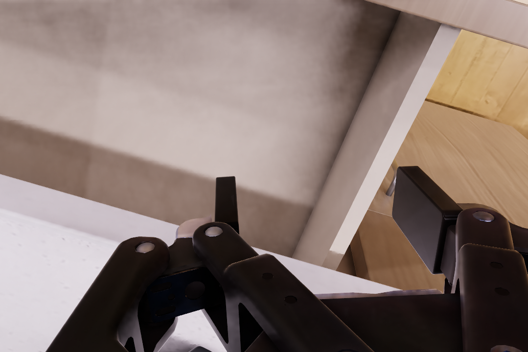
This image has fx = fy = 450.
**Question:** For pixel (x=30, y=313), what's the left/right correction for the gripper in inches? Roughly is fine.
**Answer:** Left 7 inches.

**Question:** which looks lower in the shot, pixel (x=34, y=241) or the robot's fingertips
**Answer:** Pixel (x=34, y=241).

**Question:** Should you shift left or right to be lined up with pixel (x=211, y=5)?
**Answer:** Left.

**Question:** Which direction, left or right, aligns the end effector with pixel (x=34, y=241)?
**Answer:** Left.

